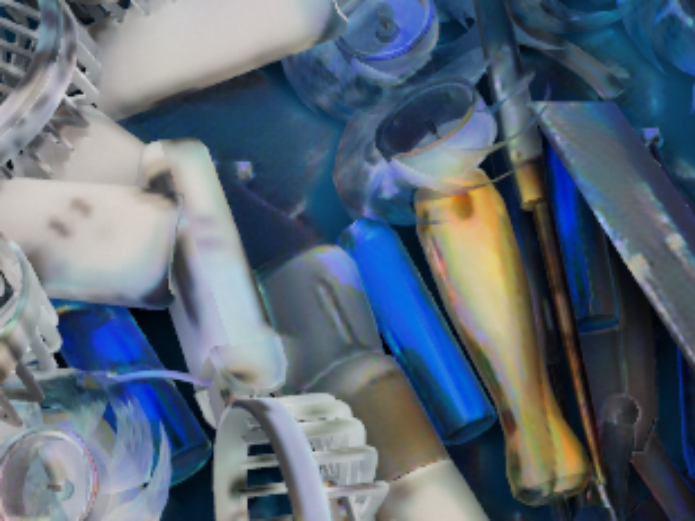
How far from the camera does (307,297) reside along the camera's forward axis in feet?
1.015

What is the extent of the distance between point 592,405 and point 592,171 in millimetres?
50

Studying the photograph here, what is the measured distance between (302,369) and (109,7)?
0.106m

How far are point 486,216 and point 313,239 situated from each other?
0.047 metres

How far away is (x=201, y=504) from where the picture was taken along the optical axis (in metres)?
0.321

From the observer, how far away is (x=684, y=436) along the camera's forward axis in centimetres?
29.5

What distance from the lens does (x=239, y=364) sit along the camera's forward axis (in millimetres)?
295

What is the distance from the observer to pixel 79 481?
299mm

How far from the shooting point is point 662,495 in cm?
29.6

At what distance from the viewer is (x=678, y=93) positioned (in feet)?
1.084

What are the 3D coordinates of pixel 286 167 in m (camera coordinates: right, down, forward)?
(-0.015, -0.023, 0.345)

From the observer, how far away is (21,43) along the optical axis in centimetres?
36.5

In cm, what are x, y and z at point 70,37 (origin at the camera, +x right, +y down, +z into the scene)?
(-6.6, -5.3, 33.3)

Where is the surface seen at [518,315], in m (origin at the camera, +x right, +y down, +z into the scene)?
(0.036, 0.012, 0.303)

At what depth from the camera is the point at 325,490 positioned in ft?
0.857
